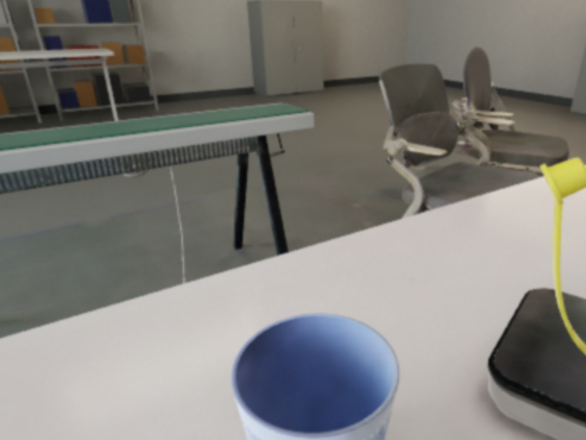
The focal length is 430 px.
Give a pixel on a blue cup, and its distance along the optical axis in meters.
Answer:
(320, 405), 0.268 meters

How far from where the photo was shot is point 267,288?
18.38 inches

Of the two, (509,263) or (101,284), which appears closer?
(509,263)

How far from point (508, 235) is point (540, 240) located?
1.53 inches

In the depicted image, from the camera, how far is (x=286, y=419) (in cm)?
26.5

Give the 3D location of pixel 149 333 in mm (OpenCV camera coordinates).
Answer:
(-129, 104, 411)

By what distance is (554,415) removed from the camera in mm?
262

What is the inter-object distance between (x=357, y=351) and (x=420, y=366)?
5.23 inches

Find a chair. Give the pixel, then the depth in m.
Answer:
(413, 132), 1.502 m

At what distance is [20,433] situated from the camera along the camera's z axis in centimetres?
32.0

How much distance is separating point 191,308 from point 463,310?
0.885 ft

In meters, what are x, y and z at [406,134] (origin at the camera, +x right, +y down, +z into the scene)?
(0.394, -0.291, 1.459)

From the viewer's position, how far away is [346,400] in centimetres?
26.0

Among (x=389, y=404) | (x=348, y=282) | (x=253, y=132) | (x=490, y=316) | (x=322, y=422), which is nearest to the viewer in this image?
(x=389, y=404)

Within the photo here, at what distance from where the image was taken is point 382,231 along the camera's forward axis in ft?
1.890

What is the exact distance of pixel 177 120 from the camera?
4.938ft

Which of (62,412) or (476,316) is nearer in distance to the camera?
(62,412)

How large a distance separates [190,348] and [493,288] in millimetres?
309

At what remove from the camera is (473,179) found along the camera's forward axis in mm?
1563
